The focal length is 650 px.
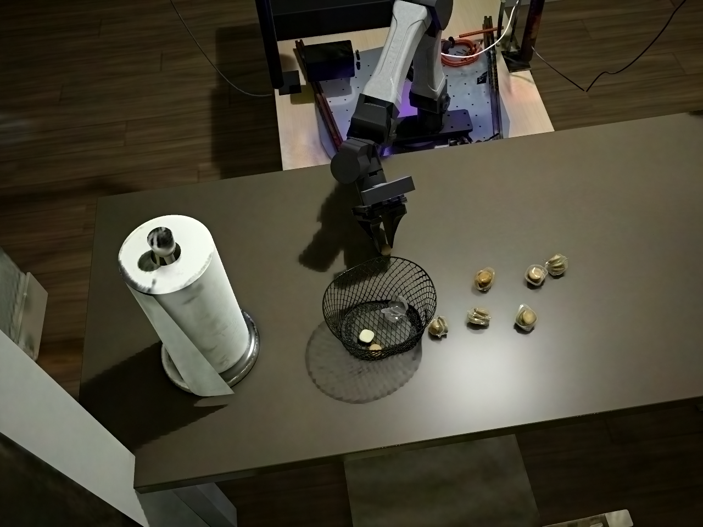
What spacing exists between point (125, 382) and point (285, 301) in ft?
1.062

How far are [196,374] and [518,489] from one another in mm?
698

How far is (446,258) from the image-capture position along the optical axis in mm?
1285

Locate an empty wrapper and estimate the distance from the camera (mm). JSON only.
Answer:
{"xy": [394, 308], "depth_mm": 1224}

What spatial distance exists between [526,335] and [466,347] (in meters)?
0.113

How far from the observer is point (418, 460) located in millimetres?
1364

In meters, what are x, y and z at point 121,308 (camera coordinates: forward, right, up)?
(1.261, -0.444, -0.087)

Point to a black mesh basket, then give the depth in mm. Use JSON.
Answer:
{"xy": [385, 351], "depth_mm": 1122}

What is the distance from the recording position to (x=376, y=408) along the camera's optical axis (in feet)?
3.685

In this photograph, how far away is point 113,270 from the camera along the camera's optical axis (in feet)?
4.305

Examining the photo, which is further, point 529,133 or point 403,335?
point 529,133

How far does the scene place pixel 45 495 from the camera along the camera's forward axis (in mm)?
661

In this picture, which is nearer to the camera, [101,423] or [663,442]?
[101,423]

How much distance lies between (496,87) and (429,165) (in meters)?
0.399

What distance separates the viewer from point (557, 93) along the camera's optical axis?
2.817m

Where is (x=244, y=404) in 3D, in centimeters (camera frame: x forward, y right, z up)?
(114.0, -18.6, -24.7)

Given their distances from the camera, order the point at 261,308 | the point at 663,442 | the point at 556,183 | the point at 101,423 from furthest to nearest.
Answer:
the point at 663,442, the point at 556,183, the point at 261,308, the point at 101,423

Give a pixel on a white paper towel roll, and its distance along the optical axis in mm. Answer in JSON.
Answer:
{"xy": [208, 322], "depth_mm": 1015}

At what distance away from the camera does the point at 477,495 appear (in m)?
1.318

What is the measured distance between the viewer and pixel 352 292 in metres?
1.201
